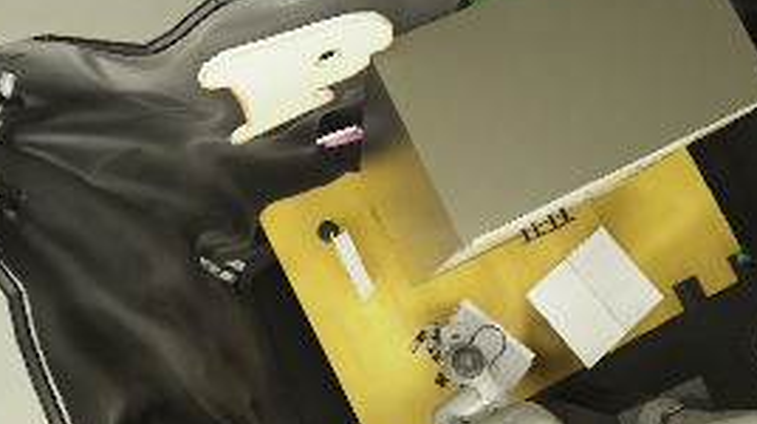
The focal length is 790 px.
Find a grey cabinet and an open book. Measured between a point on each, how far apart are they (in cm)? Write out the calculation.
Grey cabinet: pixel (549, 94), depth ≈ 116.3 cm
Open book: pixel (600, 286), depth ≈ 219.4 cm
Offset in the image plane ≈ 46.3 cm
Depth offset = 219.4 − 116.3 = 103.1 cm
Straight-line distance = √(offset in the image plane² + depth offset²) = √(46.3² + 103.1²) = 113.0 cm
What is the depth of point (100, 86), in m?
0.895
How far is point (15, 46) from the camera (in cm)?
78.0
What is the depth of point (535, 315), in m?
2.191
